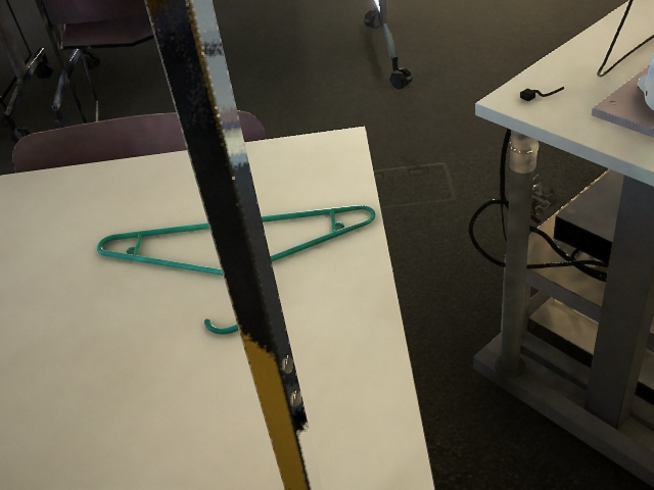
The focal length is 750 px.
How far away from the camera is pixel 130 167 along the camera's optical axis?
1293 millimetres

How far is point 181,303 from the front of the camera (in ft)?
3.33

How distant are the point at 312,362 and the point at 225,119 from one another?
55.1cm

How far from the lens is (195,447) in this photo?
835 millimetres

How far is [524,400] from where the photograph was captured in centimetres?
165.9

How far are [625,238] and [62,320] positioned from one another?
35.45 inches

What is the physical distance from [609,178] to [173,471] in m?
1.23

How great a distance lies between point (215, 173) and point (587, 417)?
1360 mm

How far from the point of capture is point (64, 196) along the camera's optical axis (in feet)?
4.10

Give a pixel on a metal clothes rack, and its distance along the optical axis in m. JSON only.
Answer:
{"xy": [181, 26], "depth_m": 0.361}

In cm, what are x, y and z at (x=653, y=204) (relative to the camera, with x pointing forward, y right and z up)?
(117.9, 51.4, 6.4)

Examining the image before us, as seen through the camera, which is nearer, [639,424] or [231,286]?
[231,286]

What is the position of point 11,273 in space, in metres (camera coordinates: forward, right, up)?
(1.110, -0.467, -0.042)

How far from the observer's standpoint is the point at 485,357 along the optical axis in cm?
171.7

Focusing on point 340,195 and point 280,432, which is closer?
point 280,432

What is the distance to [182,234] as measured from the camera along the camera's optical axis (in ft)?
3.72

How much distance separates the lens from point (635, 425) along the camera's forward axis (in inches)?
61.23

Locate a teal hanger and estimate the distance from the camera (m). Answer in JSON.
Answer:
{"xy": [102, 241], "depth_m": 1.129}

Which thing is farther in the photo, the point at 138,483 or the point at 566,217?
the point at 566,217
